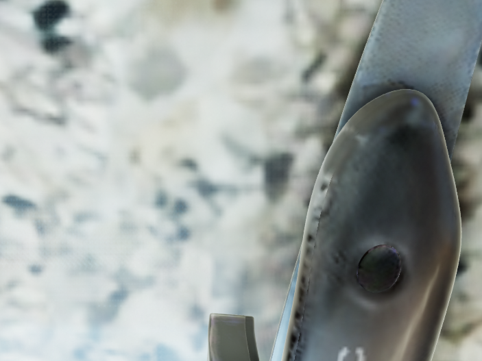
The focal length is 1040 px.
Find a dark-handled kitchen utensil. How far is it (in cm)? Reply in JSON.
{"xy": [360, 299], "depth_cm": 15.3}
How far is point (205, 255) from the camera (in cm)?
16.9
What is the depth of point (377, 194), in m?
0.15
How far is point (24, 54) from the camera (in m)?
0.15
